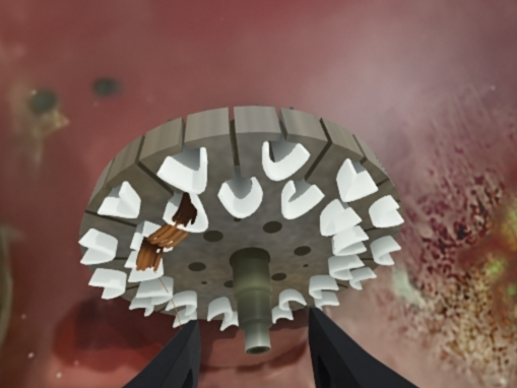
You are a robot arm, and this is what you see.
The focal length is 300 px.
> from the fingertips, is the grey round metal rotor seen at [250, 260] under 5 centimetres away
Yes
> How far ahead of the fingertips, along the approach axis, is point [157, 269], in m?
0.023 metres
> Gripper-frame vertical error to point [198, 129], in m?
Up by 0.068 metres
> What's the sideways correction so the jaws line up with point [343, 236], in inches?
Right by 1.5 inches
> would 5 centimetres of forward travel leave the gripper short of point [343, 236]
No
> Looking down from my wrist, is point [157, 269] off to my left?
Yes
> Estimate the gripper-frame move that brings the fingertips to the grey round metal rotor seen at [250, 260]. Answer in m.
Left by 0.001 metres, up by 0.010 metres and forward by 0.027 metres
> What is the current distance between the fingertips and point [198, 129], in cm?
7.1 centimetres
